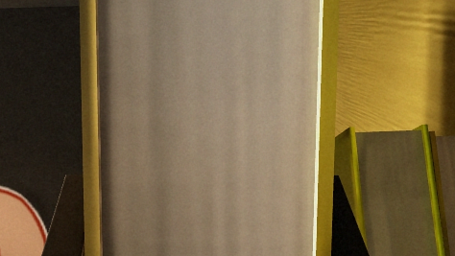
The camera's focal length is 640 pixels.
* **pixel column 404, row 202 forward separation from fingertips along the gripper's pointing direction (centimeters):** 13.1
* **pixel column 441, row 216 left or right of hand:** right
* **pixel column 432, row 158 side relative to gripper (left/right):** right
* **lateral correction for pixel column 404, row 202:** right
